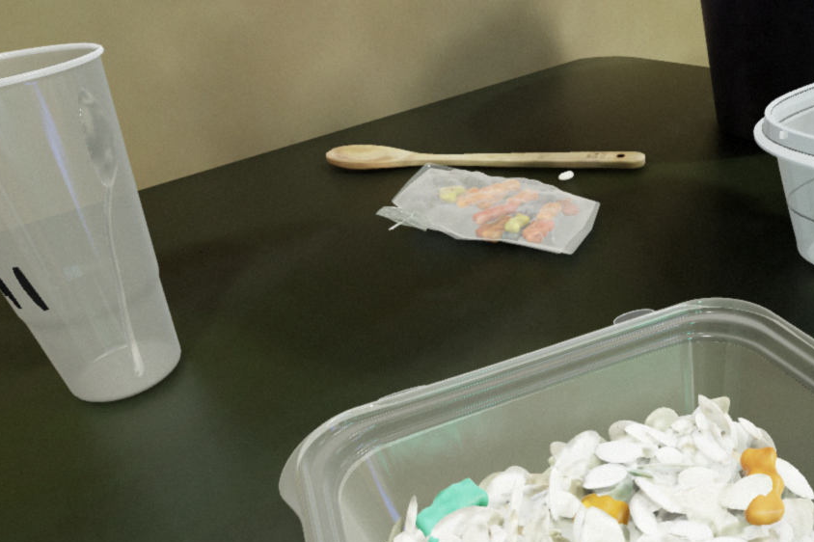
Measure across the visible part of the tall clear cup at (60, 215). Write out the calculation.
Actual size ≈ 18.7 cm
Opposite edges: (18, 50), (109, 401)
Size in pixels = sqrt((109 - 18)^2 + (401 - 50)^2) = 363 px
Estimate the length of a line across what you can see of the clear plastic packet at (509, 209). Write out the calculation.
Actual size ≈ 15.2 cm
Opposite edges: (396, 193), (594, 222)
Size in pixels = sqrt((594 - 396)^2 + (222 - 193)^2) = 200 px
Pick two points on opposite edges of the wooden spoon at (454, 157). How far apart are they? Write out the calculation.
Actual size ≈ 29.9 cm
Opposite edges: (326, 157), (644, 157)
Size in pixels = 644 - 326 = 318 px
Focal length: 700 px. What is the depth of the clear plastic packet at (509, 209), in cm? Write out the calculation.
Distance = focal length * actual size / size in pixels = 700 * 15.2 / 200 = 53.2 cm
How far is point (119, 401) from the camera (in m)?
0.386
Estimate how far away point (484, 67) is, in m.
0.870
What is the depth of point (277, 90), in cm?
73.8
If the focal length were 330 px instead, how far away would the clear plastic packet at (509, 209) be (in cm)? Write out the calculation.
Distance = focal length * actual size / size in pixels = 330 * 15.2 / 200 = 25.1 cm
